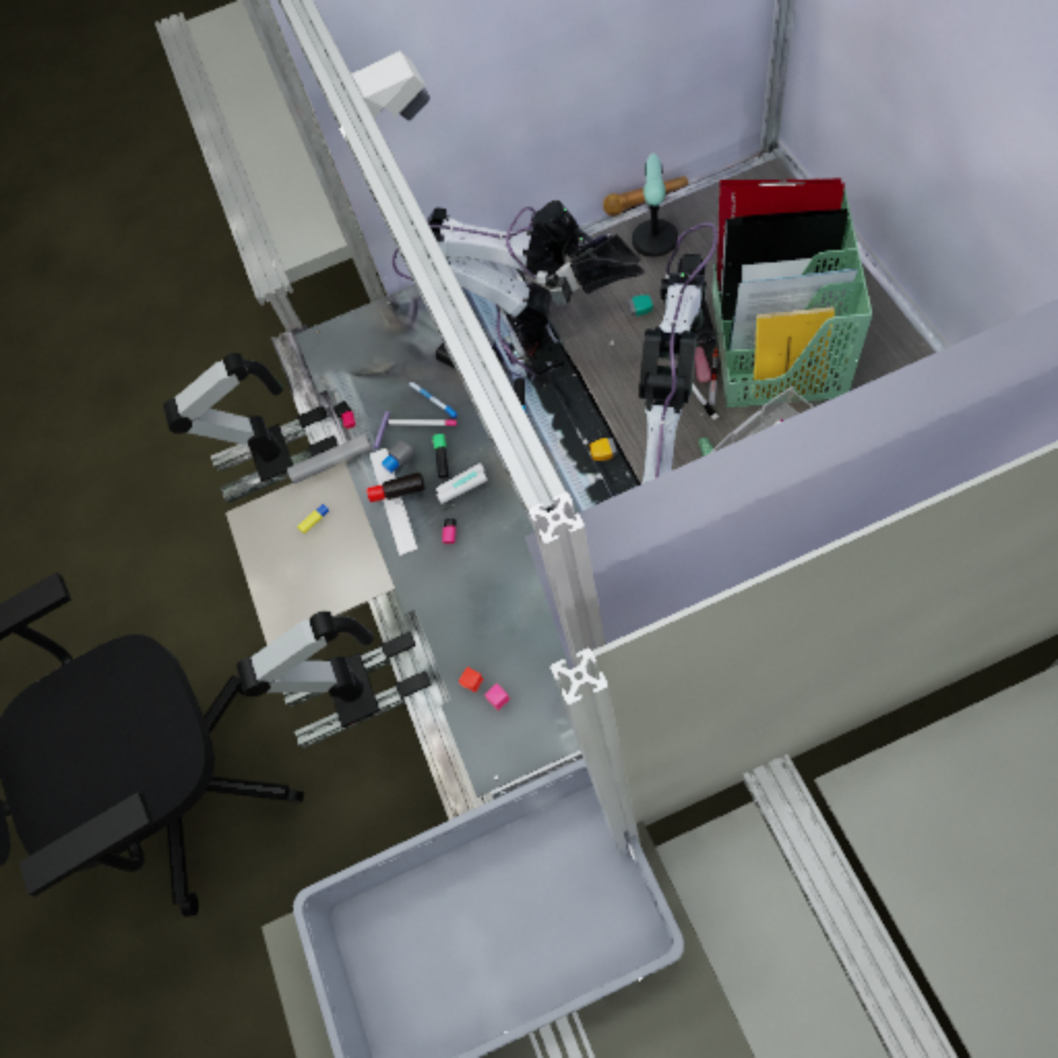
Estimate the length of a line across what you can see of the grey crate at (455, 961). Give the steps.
True span ~ 56.6 cm
Edges: (320, 1006), (644, 854)
Span in the image = sqrt((644 - 320)**2 + (1006 - 854)**2) = 358 px
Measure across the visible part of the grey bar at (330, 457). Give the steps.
True span ~ 19.1 cm
Edges: (289, 476), (369, 441)
Span in the image = sqrt((369 - 289)**2 + (476 - 441)**2) = 87 px
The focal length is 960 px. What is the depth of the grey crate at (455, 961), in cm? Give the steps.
Depth = focal length * true span / span in the image = 960 * 56.6 / 358 = 151.8 cm
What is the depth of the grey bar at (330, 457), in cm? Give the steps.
Depth = focal length * true span / span in the image = 960 * 19.1 / 87 = 210.8 cm
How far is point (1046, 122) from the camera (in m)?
1.545
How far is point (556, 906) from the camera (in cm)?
166.6
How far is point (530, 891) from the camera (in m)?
1.682
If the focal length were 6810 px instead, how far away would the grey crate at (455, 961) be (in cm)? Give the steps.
Depth = focal length * true span / span in the image = 6810 * 56.6 / 358 = 1076.7 cm
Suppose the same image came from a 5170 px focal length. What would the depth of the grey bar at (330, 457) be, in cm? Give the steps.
Depth = focal length * true span / span in the image = 5170 * 19.1 / 87 = 1135.0 cm
